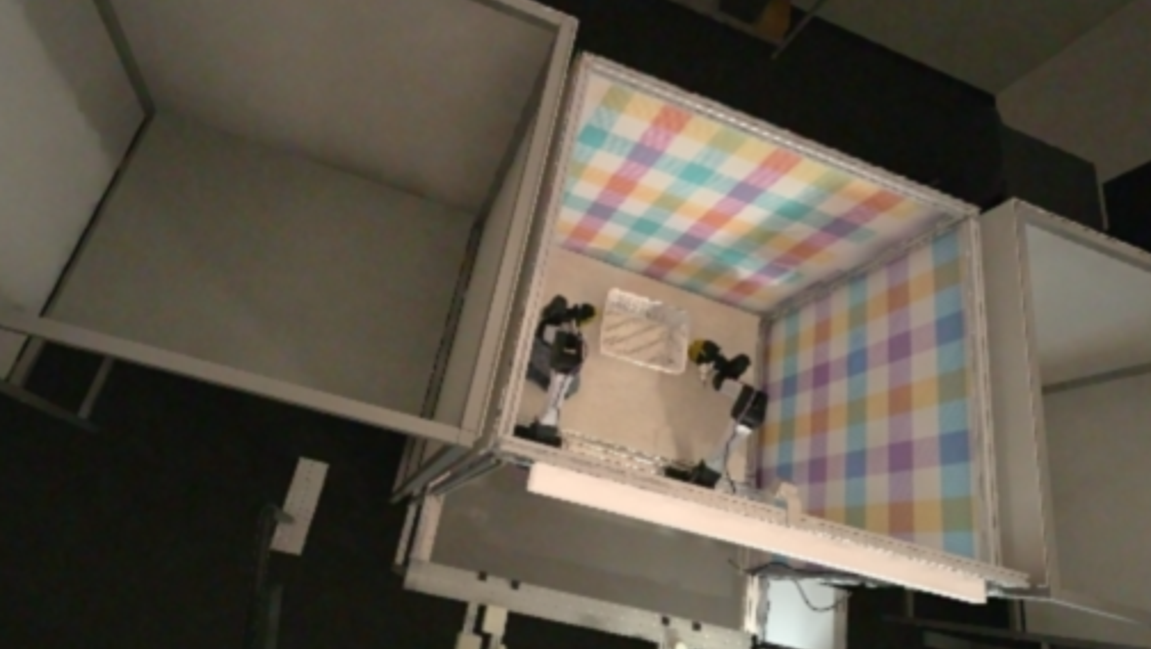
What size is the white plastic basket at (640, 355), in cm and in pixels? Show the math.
Real size ≈ 34.1 cm
Edge pixels: (600, 318), (687, 343)
Apparent size = √((687 - 600)² + (343 - 318)²) = 91 px
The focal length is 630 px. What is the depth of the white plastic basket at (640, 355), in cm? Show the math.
Distance = focal length · real size / apparent size = 630 · 34.1 / 91 = 236.1 cm
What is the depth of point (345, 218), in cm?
227.1
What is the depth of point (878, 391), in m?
1.994
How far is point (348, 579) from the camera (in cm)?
260.9
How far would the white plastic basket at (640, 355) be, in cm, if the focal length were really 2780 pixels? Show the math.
Distance = focal length · real size / apparent size = 2780 · 34.1 / 91 = 1041.7 cm
